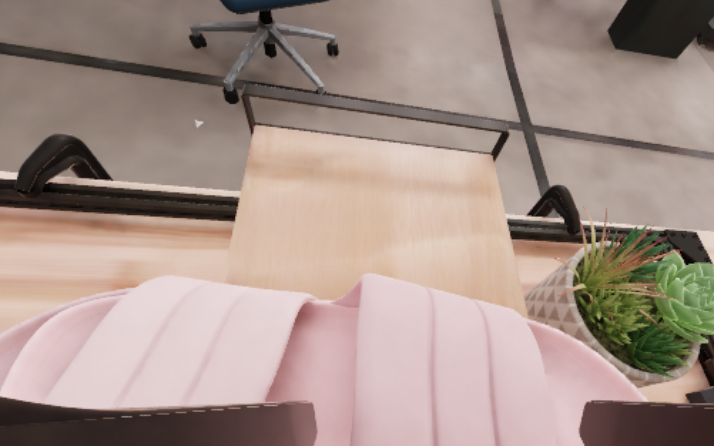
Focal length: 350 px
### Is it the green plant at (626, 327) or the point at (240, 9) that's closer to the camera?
the green plant at (626, 327)

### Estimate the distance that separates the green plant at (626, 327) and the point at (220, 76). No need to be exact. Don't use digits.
seventy-six inches

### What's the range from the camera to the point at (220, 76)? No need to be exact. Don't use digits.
seventy-three inches

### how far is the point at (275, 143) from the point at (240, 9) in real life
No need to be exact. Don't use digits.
fifty-three inches

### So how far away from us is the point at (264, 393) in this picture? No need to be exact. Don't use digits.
five inches

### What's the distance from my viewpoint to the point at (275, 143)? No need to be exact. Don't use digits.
eleven inches

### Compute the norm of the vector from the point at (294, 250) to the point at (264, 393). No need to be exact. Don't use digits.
five inches

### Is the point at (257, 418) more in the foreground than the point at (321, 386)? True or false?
true

